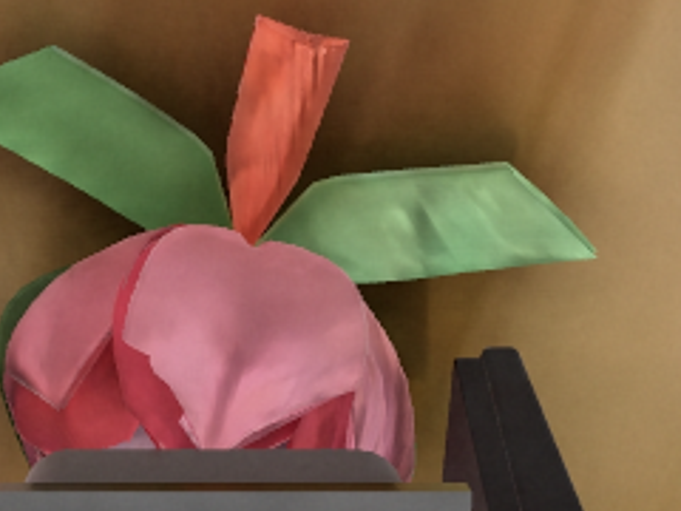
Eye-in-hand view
Operator: Give me the range from the camera to point (239, 396). A rough figure will do.
Robot: About 16 cm
Operator: Tell me if point (489, 231) is nearer to the camera than 28 cm.
Robot: Yes
Operator: How far away from the viewer does point (100, 194) sit? A rough figure will do.
Robot: About 18 cm
Operator: What's the spatial distance between point (239, 396) and point (302, 55)? A rough figure will do.
Robot: About 3 cm
Operator: What's the straight distance from point (489, 231) over to point (163, 427)? A rough figure will do.
Robot: About 5 cm
